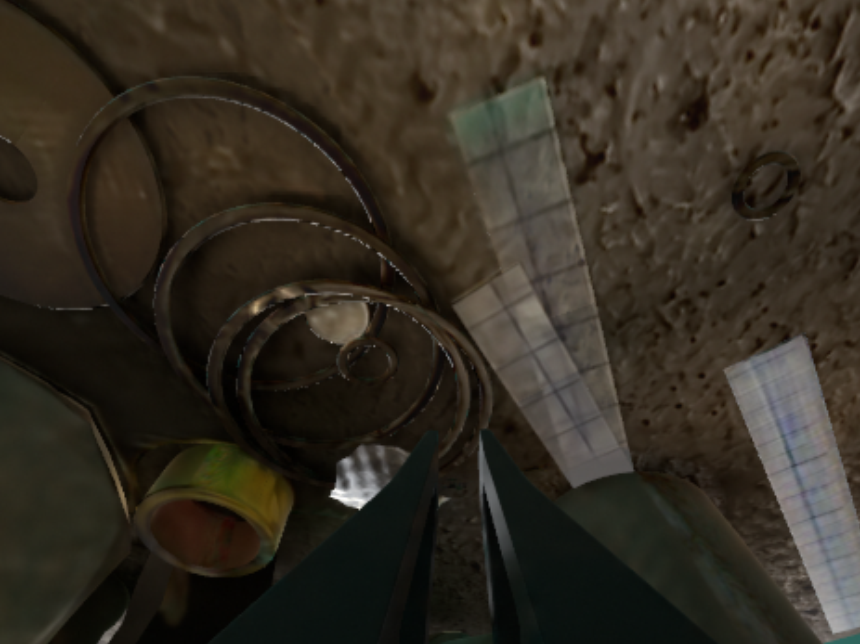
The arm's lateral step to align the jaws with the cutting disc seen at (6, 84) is 5 inches to the left.
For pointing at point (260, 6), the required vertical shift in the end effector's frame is up.
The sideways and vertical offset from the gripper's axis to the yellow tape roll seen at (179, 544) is 5 inches to the left and 3 inches down.
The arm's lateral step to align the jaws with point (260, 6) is 2 inches to the left.
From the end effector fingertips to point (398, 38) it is 4 inches.
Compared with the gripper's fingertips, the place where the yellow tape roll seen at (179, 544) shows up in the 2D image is lower.
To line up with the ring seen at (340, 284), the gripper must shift left.
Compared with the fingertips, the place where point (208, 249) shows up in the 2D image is higher.
